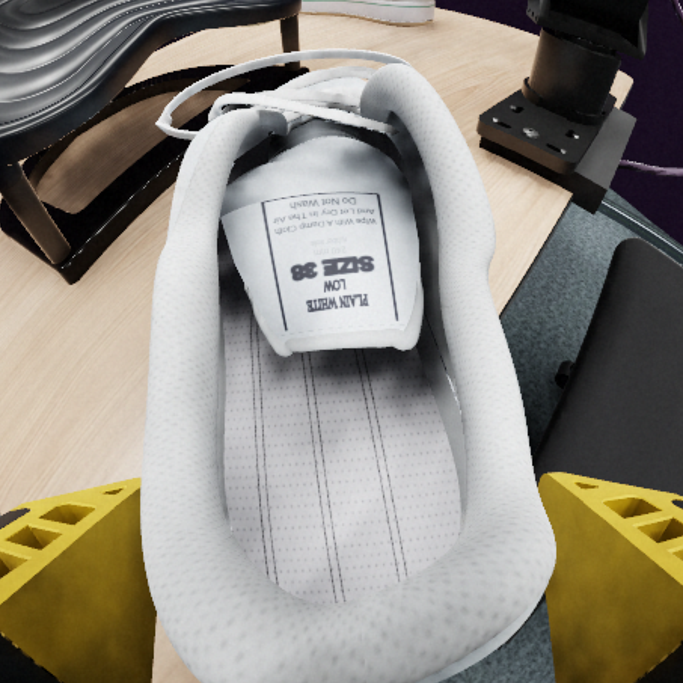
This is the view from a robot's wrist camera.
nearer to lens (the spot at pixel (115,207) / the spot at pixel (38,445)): spot at pixel (38,445)
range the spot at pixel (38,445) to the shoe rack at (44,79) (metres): 0.191
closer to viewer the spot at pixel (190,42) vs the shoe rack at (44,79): shoe rack at (44,79)
